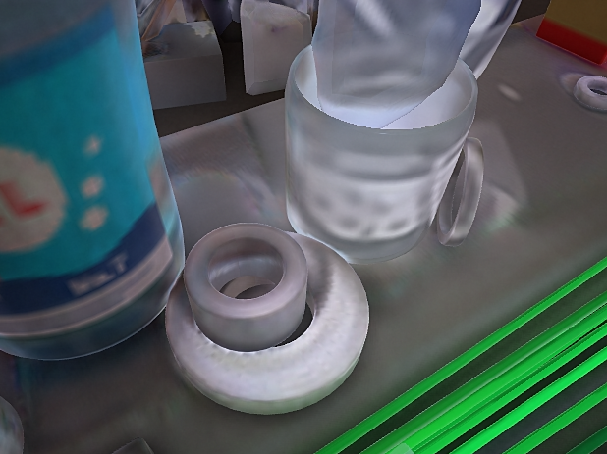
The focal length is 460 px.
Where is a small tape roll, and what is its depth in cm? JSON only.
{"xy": [272, 253], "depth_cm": 21.8}
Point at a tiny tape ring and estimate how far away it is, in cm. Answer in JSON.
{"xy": [597, 81], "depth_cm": 37.1}
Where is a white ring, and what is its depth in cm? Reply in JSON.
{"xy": [338, 298], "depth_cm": 23.2}
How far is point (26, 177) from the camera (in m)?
0.140
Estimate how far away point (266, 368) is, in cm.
20.9
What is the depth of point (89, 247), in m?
0.175
